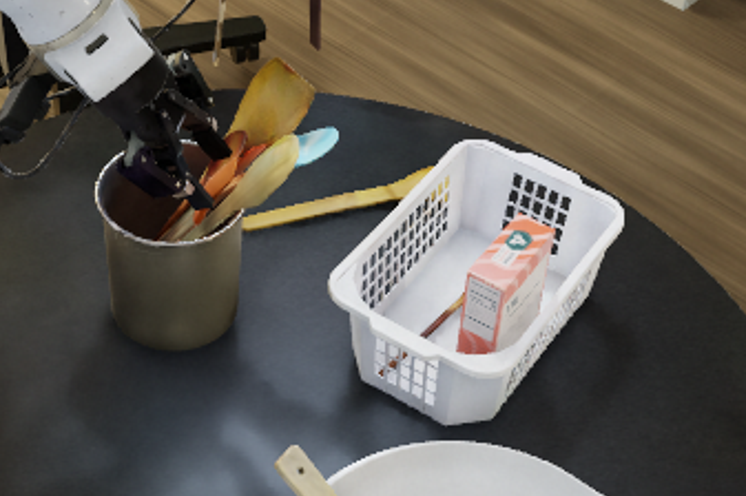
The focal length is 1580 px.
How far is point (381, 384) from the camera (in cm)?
153.1
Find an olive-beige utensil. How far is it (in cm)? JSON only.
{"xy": [275, 156], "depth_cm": 139.5}
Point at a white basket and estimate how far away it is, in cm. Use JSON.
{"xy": [410, 306], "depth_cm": 161.2}
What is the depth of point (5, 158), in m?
1.743
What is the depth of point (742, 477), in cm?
148.5
